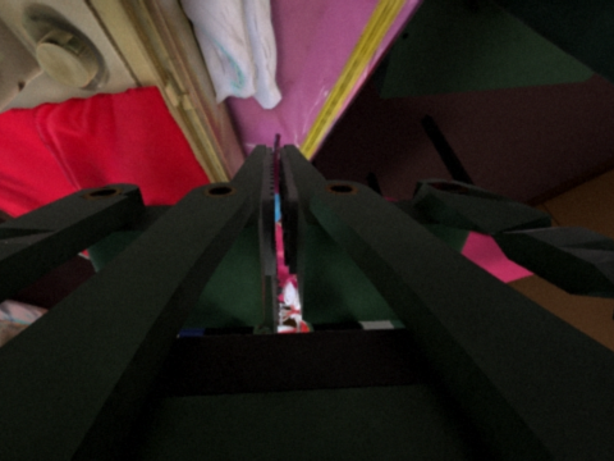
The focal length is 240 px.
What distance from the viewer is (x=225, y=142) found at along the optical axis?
22.8 centimetres

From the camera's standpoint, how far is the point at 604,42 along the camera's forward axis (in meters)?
0.370

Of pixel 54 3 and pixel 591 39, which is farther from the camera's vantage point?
pixel 591 39

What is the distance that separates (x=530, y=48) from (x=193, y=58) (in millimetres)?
850

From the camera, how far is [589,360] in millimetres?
17

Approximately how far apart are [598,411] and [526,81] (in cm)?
100.6

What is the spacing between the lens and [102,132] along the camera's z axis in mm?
152

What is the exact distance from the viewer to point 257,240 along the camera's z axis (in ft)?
0.137

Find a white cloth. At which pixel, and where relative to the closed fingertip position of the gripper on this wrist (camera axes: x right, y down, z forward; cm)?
(220, 32), offset (-4.6, -10.9, 4.7)

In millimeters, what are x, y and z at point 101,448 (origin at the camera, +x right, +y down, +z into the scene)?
(-11, 12, 12)

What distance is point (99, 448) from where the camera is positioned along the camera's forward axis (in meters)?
0.012

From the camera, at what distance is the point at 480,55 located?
65.3 centimetres

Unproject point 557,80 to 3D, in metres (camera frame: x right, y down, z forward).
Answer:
(0.668, -0.412, 0.742)

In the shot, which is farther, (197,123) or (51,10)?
(197,123)

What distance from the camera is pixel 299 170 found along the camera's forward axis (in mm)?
72

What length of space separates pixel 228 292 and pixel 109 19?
0.520 ft

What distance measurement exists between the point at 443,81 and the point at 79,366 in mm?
875

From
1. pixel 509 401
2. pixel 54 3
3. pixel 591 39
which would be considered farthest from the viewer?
pixel 591 39
